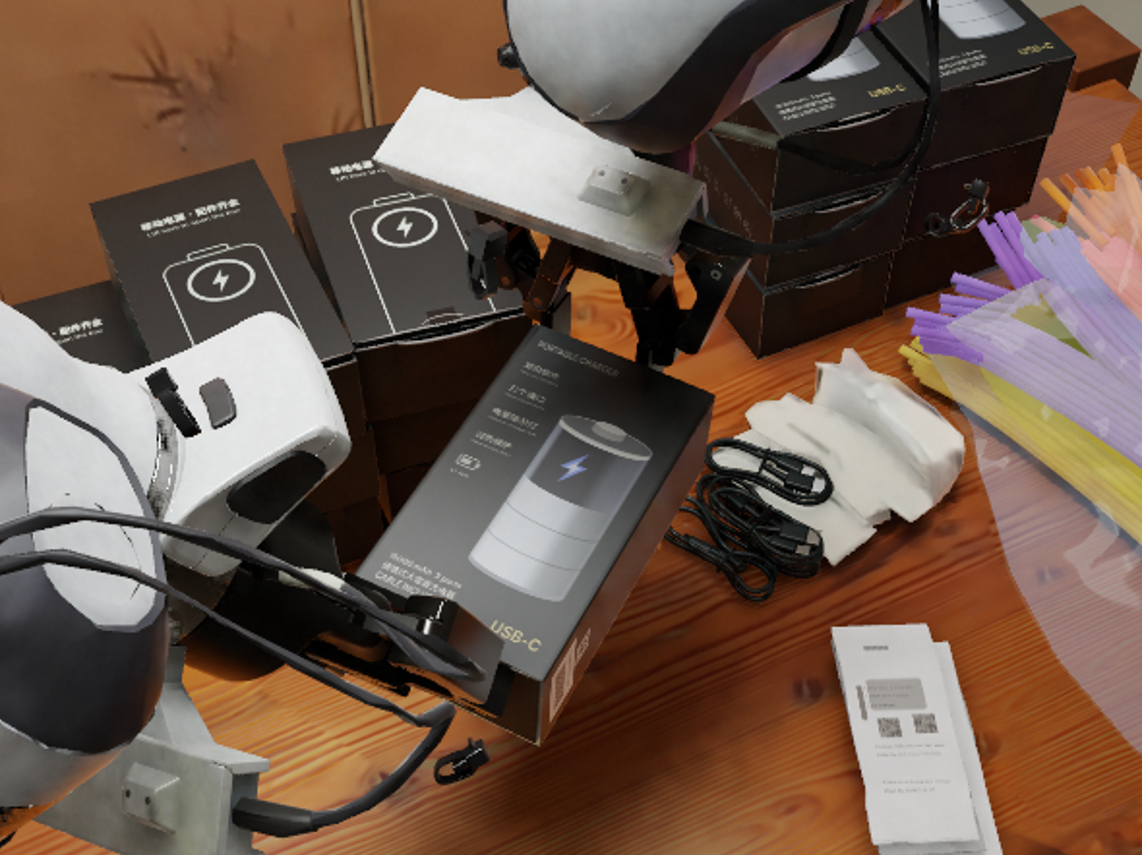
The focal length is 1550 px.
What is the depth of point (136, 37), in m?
1.339
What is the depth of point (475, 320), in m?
0.823
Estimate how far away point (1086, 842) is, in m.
0.814
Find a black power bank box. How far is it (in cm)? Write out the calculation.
Pixel: (570, 534)
Endpoints: (437, 459), (638, 578)
Size in the image = √((638 − 437)² + (578 − 459)²) = 234 px
Actual size ≈ 11.2 cm
Distance from the camera = focal length × actual size ÷ size in the image = 1550 × 11.2 ÷ 234 = 74.2 cm
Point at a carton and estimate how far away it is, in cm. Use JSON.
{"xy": [962, 115], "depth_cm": 96.1}
